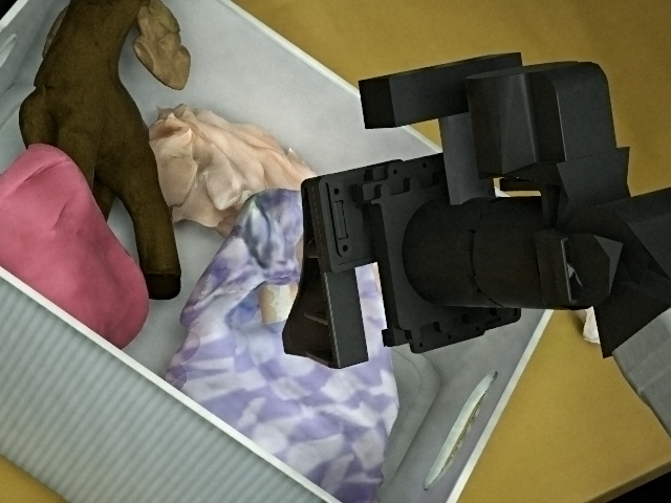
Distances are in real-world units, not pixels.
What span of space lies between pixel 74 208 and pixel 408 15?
503 millimetres

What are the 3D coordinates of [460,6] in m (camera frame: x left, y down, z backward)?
(-0.097, -0.190, -1.952)

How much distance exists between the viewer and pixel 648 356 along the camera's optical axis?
1.171 metres

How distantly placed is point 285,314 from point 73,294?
152 mm

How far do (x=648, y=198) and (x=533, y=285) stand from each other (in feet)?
0.261

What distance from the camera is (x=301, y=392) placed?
1.564 m

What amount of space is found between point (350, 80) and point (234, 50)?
0.782 feet

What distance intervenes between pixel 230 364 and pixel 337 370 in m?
0.075

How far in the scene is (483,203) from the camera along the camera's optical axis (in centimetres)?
127.8

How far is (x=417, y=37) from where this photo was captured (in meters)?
1.911

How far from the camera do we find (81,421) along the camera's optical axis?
1.478m

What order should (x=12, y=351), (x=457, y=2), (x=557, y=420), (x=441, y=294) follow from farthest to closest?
(x=457, y=2), (x=557, y=420), (x=12, y=351), (x=441, y=294)

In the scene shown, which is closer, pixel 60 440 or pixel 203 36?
pixel 60 440

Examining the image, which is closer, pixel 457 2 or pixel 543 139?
pixel 543 139

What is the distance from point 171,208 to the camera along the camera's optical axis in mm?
1658

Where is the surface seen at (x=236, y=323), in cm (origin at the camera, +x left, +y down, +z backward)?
(6.2, 4.5, -158.9)

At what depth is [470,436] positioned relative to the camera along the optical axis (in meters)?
1.528

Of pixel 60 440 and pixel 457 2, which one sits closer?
pixel 60 440

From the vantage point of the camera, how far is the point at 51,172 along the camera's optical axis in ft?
4.909

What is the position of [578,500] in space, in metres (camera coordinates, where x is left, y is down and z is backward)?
(-0.166, 0.170, -1.725)

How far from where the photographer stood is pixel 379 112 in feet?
4.175

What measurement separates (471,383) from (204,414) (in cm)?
27.1

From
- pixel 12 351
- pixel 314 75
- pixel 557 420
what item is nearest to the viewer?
pixel 12 351
